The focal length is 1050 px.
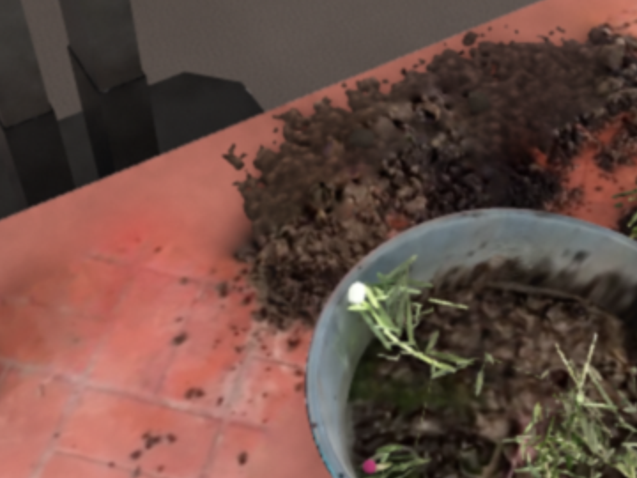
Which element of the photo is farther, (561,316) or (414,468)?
(561,316)

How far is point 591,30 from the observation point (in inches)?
33.84

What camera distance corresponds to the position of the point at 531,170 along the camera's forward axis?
760 millimetres

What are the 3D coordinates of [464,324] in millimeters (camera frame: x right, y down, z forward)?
(85, 50, 610)

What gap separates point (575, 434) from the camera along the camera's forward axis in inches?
19.62

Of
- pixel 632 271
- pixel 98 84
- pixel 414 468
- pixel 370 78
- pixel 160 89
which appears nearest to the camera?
pixel 414 468

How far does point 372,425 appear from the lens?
1.869 feet

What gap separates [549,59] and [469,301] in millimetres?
296

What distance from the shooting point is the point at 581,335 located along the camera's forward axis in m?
0.60

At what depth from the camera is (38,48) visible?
1.91 metres

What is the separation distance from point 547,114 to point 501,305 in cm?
23.5

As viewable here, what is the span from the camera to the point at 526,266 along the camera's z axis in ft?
2.02

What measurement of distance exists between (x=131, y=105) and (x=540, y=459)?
65.3 cm

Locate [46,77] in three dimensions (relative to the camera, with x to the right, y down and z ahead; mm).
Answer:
(-482, -288, 1867)

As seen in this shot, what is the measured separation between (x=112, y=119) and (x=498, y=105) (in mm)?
413

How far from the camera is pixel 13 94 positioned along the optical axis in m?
0.95
